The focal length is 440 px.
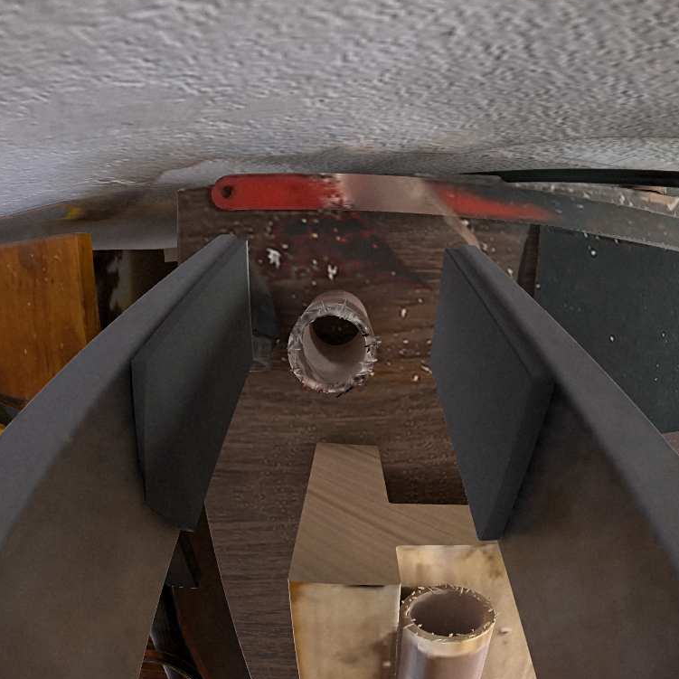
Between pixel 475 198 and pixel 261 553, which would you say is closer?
pixel 475 198

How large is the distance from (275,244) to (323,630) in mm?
113

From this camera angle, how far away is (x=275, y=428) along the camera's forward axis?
6.09 inches

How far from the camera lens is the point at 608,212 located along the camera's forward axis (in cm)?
13.5

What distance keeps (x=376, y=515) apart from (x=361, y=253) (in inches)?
3.23

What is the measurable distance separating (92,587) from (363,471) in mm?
104

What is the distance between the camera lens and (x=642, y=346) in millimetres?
139

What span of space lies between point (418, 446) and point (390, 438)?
0.035 feet

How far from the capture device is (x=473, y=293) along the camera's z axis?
0.07 meters

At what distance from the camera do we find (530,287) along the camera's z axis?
144 mm

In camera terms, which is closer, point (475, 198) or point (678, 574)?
point (678, 574)

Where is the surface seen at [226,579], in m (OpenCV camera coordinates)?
(-0.051, 0.102, 0.169)

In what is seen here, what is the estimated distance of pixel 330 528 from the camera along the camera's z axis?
0.10 m

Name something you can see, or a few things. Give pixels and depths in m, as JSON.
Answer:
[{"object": "hacksaw blade", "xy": [615, 220], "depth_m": 0.135}, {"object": "long brown pipe", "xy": [437, 616], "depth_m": 0.089}]

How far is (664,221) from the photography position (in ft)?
0.44

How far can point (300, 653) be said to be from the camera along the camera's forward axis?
78 millimetres

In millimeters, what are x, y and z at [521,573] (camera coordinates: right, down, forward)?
(22, 29, 46)

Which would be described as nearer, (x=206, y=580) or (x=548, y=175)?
(x=548, y=175)
